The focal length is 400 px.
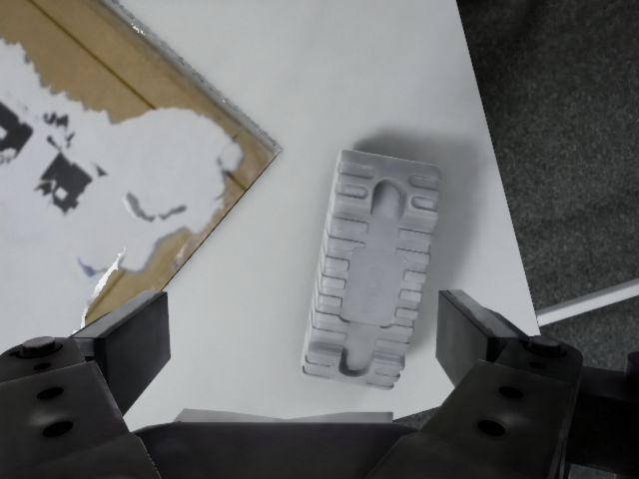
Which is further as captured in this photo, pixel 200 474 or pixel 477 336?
pixel 477 336

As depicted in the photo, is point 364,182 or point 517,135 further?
point 517,135

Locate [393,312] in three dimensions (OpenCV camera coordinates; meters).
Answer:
(0.040, 0.039, 0.215)

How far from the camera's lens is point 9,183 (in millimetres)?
251

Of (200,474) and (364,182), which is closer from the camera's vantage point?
(200,474)

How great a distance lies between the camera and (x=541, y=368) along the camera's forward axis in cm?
6.8

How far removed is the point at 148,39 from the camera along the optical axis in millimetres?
235

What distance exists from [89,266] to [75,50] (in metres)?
0.132

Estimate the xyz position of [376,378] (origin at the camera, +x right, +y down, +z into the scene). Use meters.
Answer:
(0.033, 0.080, 0.230)

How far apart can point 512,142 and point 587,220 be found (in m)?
0.278

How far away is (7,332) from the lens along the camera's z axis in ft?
0.885

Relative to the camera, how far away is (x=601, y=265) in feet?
3.343

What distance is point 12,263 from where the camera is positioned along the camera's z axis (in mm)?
261

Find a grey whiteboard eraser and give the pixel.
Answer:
(390, 202)

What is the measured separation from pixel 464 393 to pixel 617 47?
1189 mm

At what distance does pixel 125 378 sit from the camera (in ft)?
0.307

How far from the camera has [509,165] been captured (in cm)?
97.1

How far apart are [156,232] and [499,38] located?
0.955 meters
